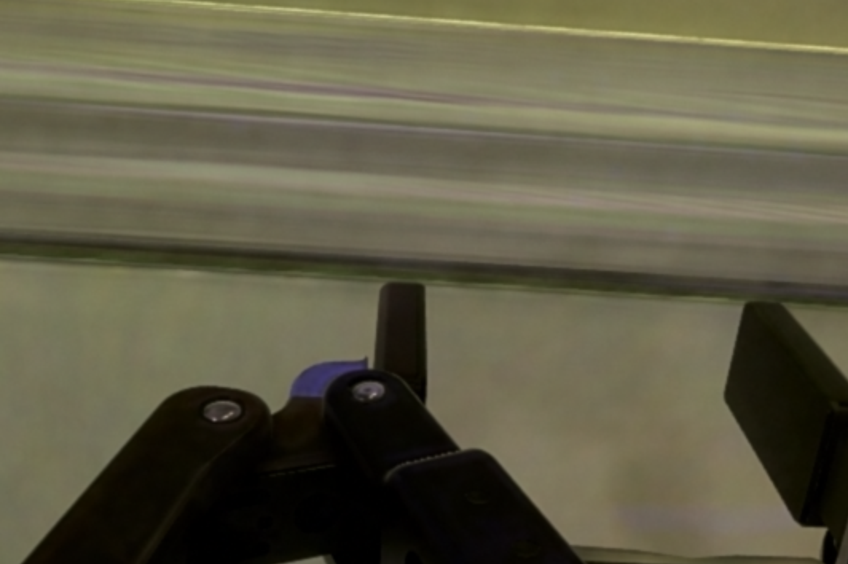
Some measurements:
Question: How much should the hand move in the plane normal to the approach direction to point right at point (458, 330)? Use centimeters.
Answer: 1.9 cm to the left and 4.0 cm down

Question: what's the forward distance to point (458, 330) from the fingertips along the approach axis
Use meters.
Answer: About 0.081 m

